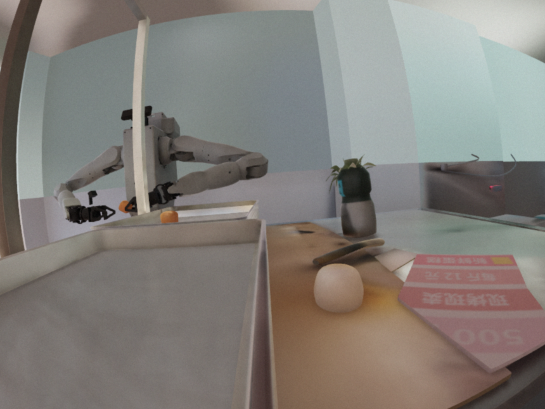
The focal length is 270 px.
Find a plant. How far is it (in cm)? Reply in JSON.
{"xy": [351, 191], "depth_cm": 77.9}
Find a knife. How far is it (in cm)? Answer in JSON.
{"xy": [334, 257], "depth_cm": 54.9}
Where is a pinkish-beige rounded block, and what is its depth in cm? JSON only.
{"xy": [339, 287], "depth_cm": 33.2}
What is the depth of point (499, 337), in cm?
18.4
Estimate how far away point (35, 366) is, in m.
0.11
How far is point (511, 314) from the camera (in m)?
0.21
